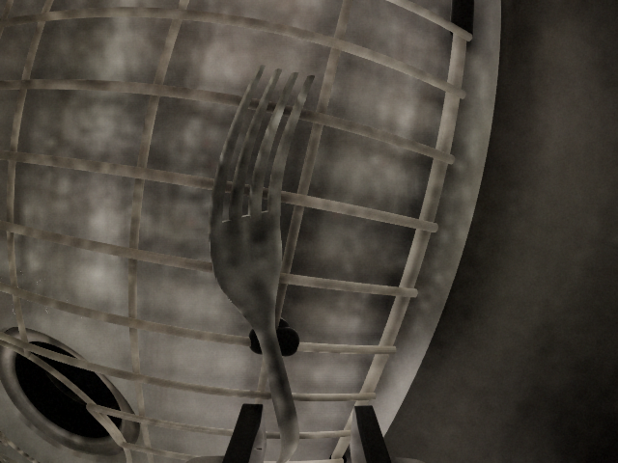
depth of point <263, 40>
Tell me briefly.
Depth: 0.098 meters.
How far back from the lens is the metal sink grid at <285, 336>? Answer in a sentence.
The metal sink grid at <285, 336> sits about 0.104 meters away.
Can you see whether point <93, 100> or point <19, 399> is farther from the camera? Answer in a sentence.
Point <19, 399> is further away.
